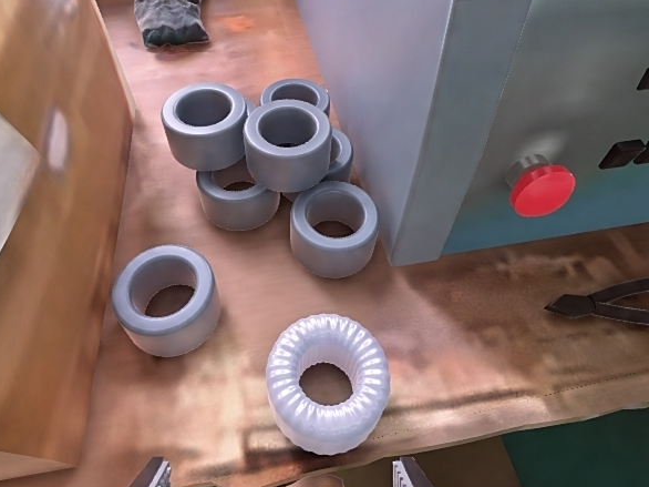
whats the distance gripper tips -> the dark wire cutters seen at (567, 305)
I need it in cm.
About 21.6cm
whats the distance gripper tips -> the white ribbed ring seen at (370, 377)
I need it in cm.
About 6.7cm
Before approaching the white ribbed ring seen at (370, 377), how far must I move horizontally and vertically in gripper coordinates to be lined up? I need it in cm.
4.3cm to the right, 2.2cm up
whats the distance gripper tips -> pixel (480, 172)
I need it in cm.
About 18.4cm
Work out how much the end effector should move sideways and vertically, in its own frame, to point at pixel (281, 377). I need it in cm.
0.2cm to the left, 2.2cm up
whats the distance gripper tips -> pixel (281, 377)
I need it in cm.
About 5.1cm
